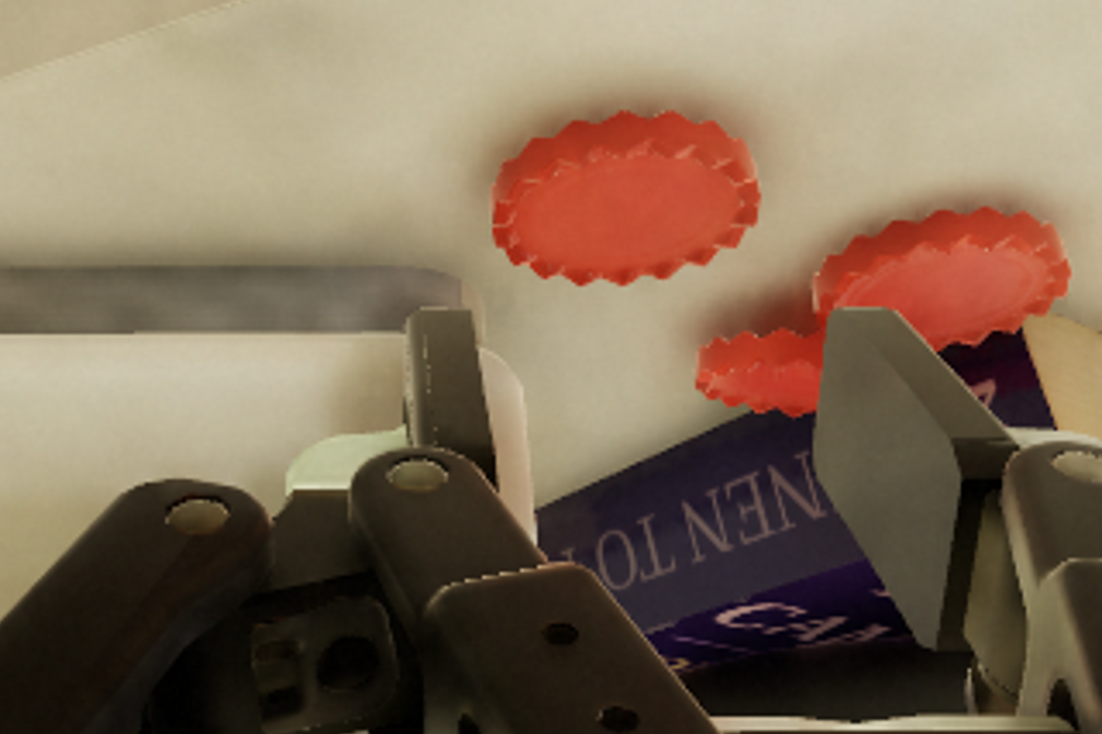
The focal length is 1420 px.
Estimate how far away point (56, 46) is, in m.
0.155
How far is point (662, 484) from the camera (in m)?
0.252
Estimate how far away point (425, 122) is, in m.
0.164
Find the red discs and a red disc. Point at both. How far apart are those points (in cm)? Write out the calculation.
Red discs: pixel (969, 253), depth ~ 18.2 cm
Red disc: pixel (642, 191), depth ~ 16.8 cm
Offset in the image plane ~ 4.5 cm
Depth offset = 18.2 - 16.8 = 1.4 cm
Distance = sqrt(offset in the image plane**2 + depth offset**2) = sqrt(4.5**2 + 1.4**2) = 4.7 cm
